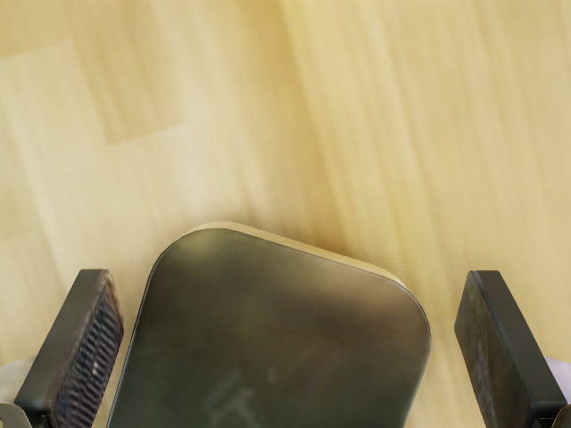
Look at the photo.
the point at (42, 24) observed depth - 14.9 cm
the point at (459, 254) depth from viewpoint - 15.6 cm
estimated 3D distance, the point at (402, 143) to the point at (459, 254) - 4.0 cm
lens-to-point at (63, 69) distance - 15.0 cm
